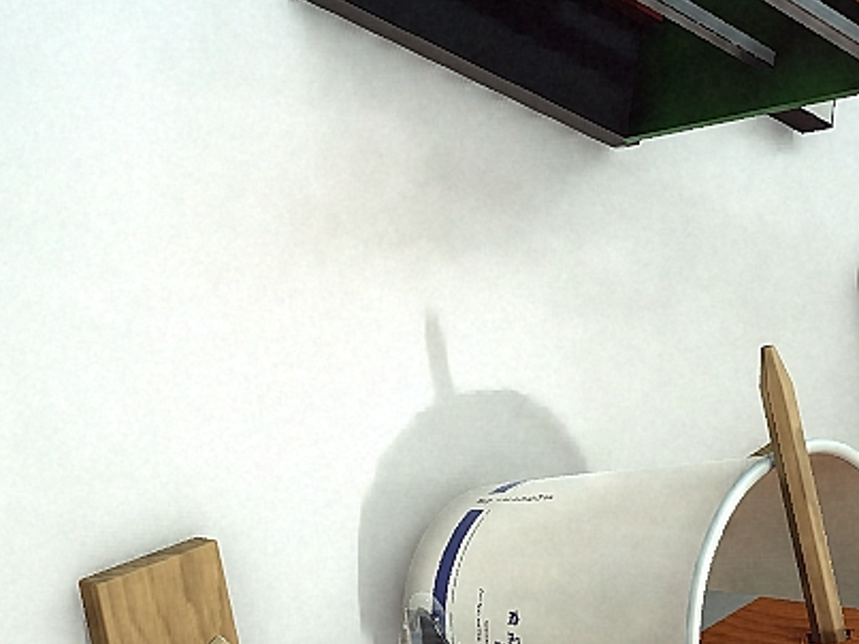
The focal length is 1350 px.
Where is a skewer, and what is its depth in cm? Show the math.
Location: (789, 459)
Endpoints: (767, 345), (831, 643)
Size in pixels = √((831 − 767)² + (643 − 345)²) = 305 px
True size ≈ 5.1 cm
Depth = focal length × true size ÷ size in pixels = 1350 × 5.1 ÷ 305 = 22.6 cm
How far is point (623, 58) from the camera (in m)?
0.333
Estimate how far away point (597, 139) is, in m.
0.335
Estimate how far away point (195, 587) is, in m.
0.251
